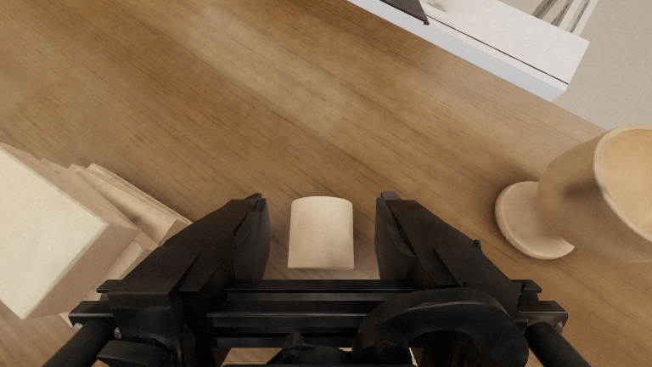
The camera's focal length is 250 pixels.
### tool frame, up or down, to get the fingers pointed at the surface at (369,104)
up

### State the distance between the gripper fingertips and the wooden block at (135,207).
3.2 in

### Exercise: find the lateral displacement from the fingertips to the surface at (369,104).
1.2 in right

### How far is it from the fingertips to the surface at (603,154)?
4.7 in

